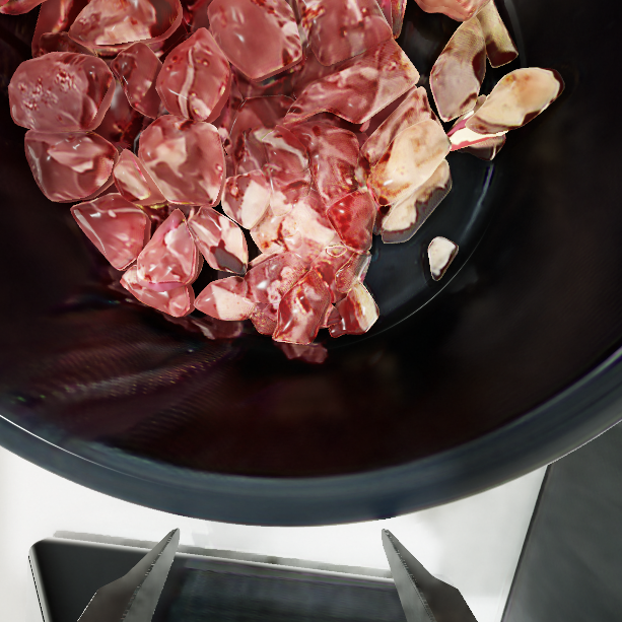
**Question:** Estimate how far from the lens the pale meat chunk at (405, 171) is.
a: 177 millimeters
b: 342 millimeters
**Answer:** a

**Question:** What's the camera depth reading for the point at (227, 112)?
a: 166 millimeters
b: 490 millimeters
c: 842 millimeters
d: 286 millimeters
**Answer:** a

**Question:** With the point at (604, 427) as zero, what's the depth of the point at (482, 395)?
a: 11 millimeters
b: 23 millimeters
**Answer:** b

**Question:** Who's farther from the camera here, the point at (225, 509) or the point at (427, 169)?
a: the point at (427, 169)
b: the point at (225, 509)
**Answer:** a

**Question:** Less than 300 millimeters from the camera: is that where the point at (244, 4) is?
a: No
b: Yes
**Answer:** b

**Question:** how about the point at (267, 78), is it farther than 80 millimeters from the camera
a: Yes
b: No
**Answer:** a

